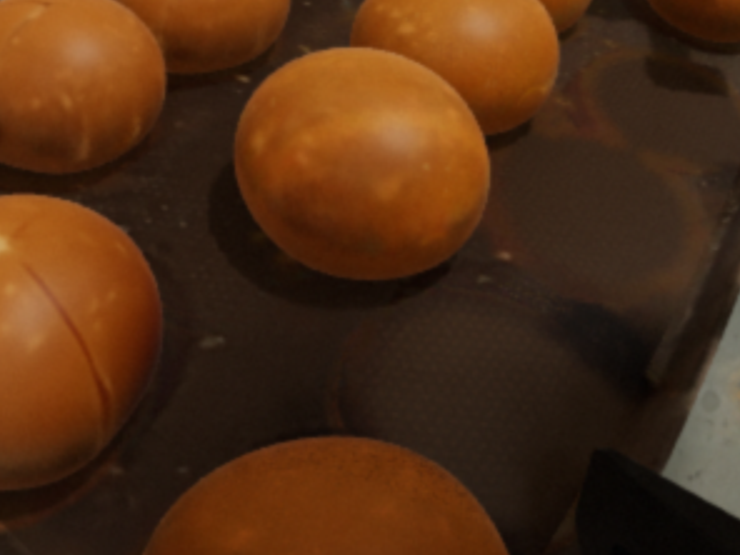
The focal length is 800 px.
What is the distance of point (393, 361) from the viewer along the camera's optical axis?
0.279 meters

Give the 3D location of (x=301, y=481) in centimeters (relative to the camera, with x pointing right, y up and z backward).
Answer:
(-1.5, -4.7, -18.0)

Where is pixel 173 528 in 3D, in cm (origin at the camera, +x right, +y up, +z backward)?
(-4.6, -6.1, -18.0)

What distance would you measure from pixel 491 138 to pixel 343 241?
0.421 ft

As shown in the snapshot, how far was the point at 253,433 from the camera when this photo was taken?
256 mm

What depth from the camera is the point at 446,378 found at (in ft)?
0.906

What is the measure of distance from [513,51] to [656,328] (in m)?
0.132

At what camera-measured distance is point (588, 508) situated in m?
0.112

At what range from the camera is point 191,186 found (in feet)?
1.088

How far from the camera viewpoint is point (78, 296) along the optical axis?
21.4cm

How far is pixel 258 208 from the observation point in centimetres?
28.6

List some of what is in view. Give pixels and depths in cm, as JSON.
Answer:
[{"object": "orange baked bun", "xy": [316, 166], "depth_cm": 26.6}]

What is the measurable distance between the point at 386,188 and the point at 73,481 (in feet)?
0.461

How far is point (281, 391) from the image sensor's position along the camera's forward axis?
0.267 meters
